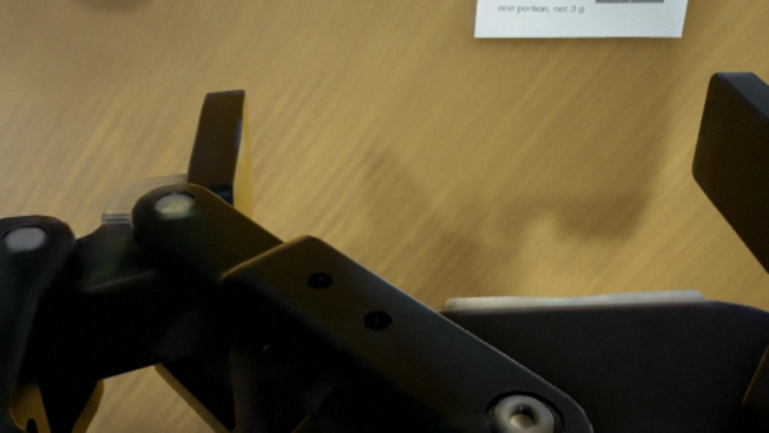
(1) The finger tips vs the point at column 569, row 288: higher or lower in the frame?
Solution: Higher.
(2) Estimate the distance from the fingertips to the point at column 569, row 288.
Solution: 12.6cm.
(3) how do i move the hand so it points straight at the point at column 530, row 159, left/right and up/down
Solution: 3.4cm right, 4.8cm down.
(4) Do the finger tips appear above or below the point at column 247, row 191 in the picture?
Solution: Above.
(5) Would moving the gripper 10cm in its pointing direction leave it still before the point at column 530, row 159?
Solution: Nope.
